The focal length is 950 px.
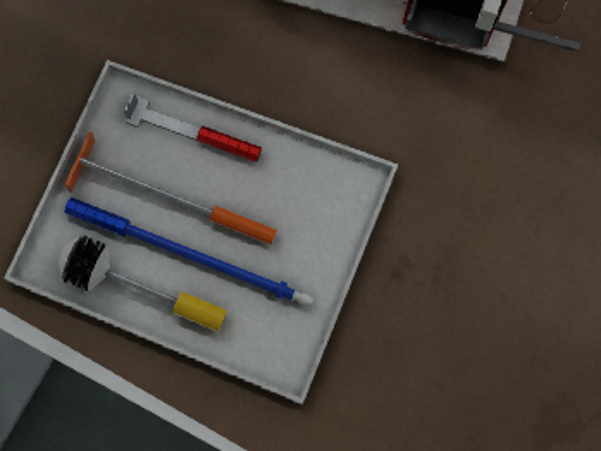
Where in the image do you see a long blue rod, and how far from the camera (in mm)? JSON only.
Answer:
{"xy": [111, 219], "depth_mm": 847}

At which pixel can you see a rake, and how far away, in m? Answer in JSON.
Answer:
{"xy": [221, 214], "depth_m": 0.849}

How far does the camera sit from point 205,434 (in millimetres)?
819

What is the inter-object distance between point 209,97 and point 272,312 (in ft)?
0.69

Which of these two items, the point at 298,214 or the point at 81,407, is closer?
the point at 298,214

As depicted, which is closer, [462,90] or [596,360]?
[596,360]

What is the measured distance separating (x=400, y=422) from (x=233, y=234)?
0.22m

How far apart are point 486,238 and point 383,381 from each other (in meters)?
0.16

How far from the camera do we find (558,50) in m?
0.92

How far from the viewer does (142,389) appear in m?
0.83

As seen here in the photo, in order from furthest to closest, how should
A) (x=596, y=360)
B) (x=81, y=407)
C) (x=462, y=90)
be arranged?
(x=81, y=407) → (x=462, y=90) → (x=596, y=360)

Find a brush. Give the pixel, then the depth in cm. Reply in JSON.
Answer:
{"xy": [86, 255], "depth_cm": 82.5}

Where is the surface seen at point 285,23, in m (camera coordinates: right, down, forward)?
(-0.016, -0.195, 0.924)

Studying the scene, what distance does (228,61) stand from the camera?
913 millimetres

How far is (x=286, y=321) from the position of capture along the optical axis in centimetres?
84.2

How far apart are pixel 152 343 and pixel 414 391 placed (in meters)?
0.23

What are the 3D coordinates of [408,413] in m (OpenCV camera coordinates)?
(0.092, 0.162, 0.827)

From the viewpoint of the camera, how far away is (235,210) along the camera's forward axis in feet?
2.85

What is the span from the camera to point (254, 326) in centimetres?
84.0

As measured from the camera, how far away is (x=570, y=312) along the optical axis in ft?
2.80
